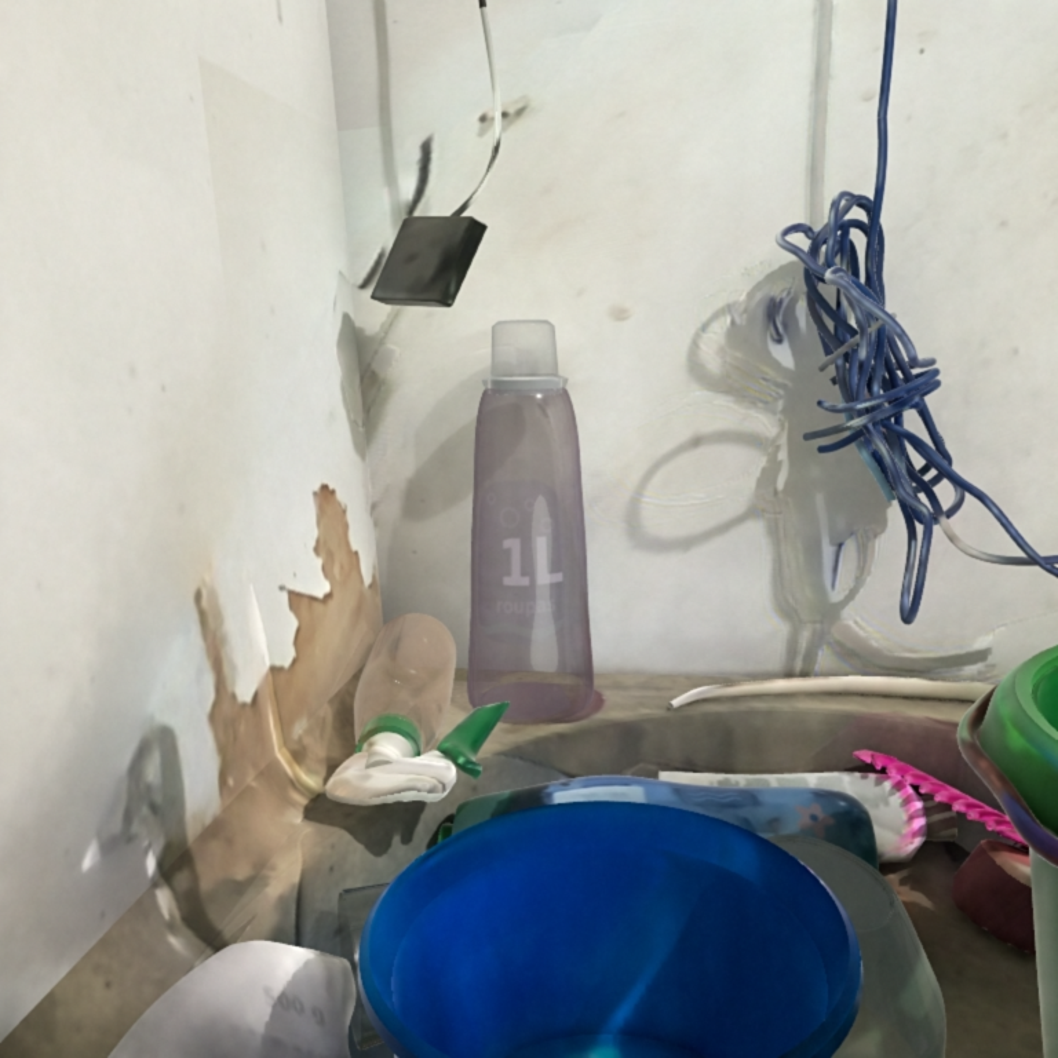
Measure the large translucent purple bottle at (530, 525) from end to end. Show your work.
Real size ≈ 21.9 cm
Edges: (530, 390), (530, 724)
Size in pixels = 724 − 390 = 334 px
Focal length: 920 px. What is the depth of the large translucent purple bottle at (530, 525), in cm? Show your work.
Depth = focal length × real size ÷ size in pixels = 920 × 21.9 ÷ 334 = 60.3 cm
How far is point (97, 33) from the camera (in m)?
0.38
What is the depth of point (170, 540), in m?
0.43
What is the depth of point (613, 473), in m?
0.66
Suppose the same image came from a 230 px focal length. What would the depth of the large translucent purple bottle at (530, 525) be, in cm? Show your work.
Depth = focal length × real size ÷ size in pixels = 230 × 21.9 ÷ 334 = 15.1 cm
